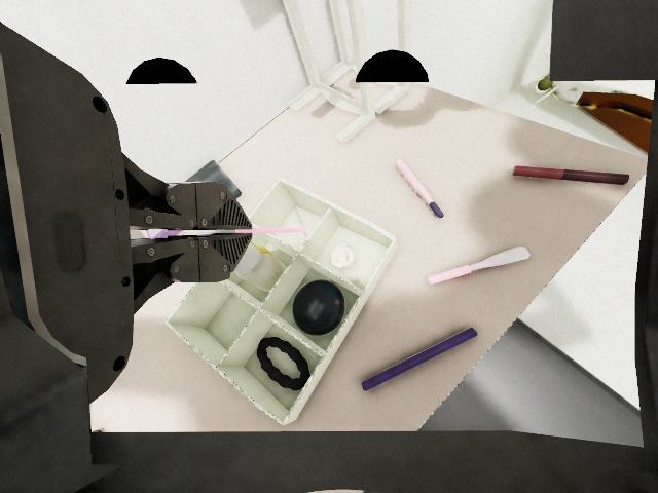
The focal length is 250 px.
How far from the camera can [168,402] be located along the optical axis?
0.303 metres

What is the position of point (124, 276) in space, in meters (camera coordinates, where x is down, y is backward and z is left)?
(0.009, -0.070, 0.058)

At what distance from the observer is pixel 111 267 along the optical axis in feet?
0.215

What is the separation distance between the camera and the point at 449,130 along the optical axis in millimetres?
368

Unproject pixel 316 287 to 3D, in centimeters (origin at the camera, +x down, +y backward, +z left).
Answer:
(4.9, -29.8, 1.5)

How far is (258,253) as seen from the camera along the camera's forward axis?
0.274 m

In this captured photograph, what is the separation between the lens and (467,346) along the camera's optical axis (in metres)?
0.246

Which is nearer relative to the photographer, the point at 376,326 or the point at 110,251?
the point at 110,251

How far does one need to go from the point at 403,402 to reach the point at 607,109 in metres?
1.340

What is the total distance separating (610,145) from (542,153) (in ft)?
3.244

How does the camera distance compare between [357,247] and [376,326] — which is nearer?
[376,326]

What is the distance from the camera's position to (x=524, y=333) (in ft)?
1.523

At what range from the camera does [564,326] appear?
0.711 m

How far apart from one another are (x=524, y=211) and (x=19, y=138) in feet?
1.232

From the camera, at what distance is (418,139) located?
0.377 metres

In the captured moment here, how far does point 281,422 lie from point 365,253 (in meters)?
0.200

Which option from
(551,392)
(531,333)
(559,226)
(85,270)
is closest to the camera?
(85,270)
